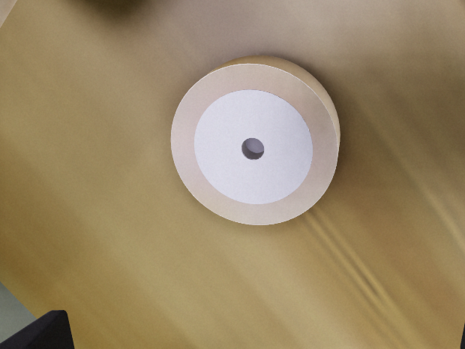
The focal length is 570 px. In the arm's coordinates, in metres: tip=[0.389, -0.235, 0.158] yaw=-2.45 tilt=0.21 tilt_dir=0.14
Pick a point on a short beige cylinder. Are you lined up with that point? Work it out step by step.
Short beige cylinder: at (277, 132)
Where the gripper would land: (322, 123)
Error right in the picture ≈ -0.019 m
Error up in the picture ≈ -0.005 m
Picture right, in the arm's axes = (cos(yaw), sin(yaw)) = (cos(-2.45), sin(-2.45)) = (-0.770, -0.638)
Picture up, in the arm's axes = (-sin(yaw), cos(yaw)) = (0.638, -0.770)
Move = error right × picture right + error up × picture up = -0.019 × (-0.770, -0.638) + (-0.005) × (0.638, -0.770) = (0.011, 0.016) m
New position = tip + move = (0.389, -0.235) + (0.011, 0.016) = (0.400, -0.219) m
Distance to move = √(0.011² + 0.016²) = 0.019 m
Lined up (within 0.02 m)? 0.019 < 0.02, so yes
